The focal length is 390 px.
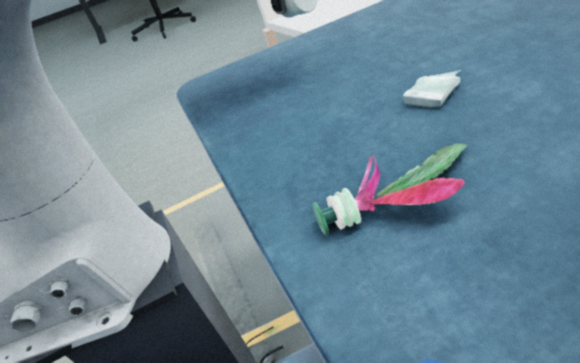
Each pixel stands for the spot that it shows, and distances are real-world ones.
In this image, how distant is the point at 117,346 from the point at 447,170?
0.425 metres

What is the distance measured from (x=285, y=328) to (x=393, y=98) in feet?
2.730

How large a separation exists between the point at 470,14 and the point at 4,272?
2.748ft

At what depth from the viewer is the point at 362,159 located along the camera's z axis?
51.2 centimetres

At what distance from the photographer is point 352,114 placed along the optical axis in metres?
0.595

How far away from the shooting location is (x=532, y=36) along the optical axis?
64.4 cm

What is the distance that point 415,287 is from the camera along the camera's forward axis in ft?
1.178

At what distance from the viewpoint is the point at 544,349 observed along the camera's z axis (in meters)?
0.296

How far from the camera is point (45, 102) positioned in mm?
323

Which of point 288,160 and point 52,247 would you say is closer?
point 52,247

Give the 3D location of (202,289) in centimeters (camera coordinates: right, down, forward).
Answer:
(-12.2, 15.1, 54.8)

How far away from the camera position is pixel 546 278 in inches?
13.27

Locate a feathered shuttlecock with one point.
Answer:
(413, 186)

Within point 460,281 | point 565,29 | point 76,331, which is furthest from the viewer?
point 565,29

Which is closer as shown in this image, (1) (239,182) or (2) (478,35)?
(1) (239,182)

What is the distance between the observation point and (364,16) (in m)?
0.879

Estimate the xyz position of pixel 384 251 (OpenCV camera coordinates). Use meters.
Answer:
(0.095, 0.071, 0.396)

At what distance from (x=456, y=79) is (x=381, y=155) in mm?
182
